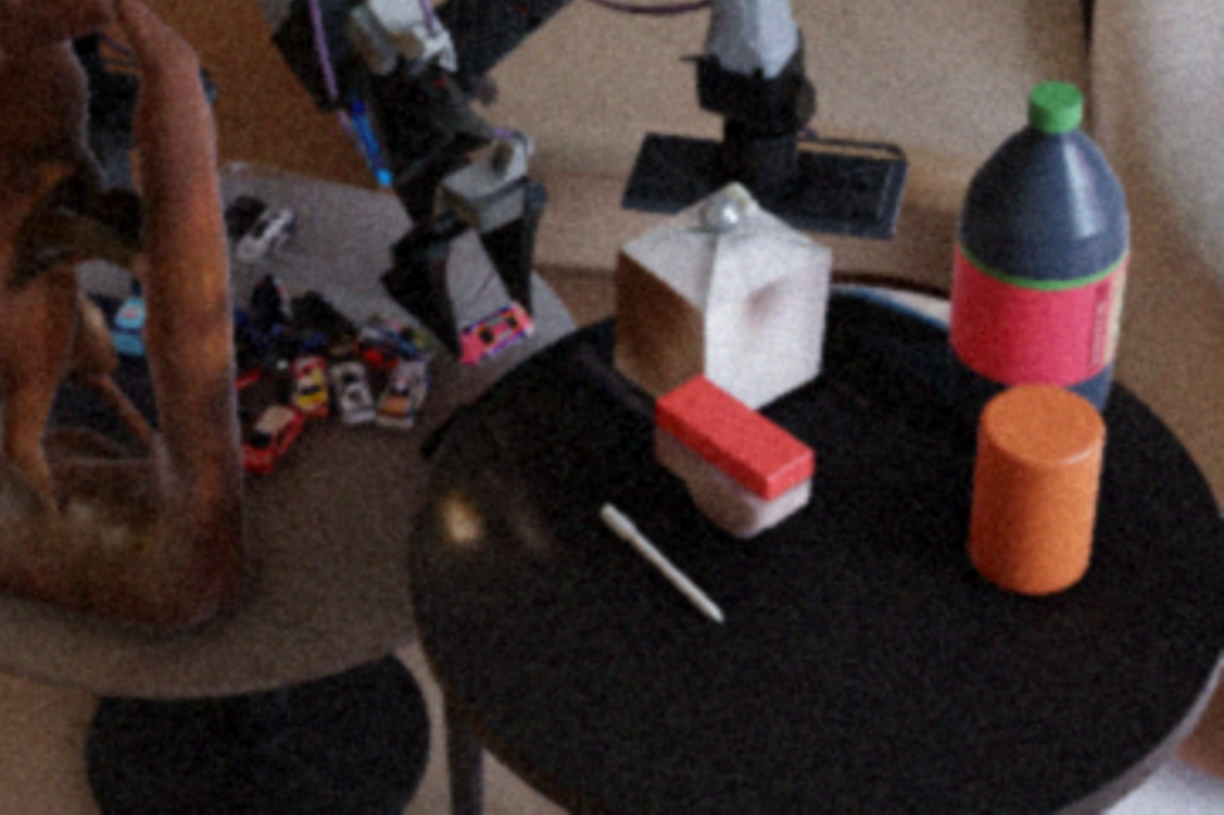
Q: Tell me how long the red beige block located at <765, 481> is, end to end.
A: 0.1 metres
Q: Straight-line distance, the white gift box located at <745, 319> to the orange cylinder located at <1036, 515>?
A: 0.2 metres
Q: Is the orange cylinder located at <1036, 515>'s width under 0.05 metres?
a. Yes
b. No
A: b
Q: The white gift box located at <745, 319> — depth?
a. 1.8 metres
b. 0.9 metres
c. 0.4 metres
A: a
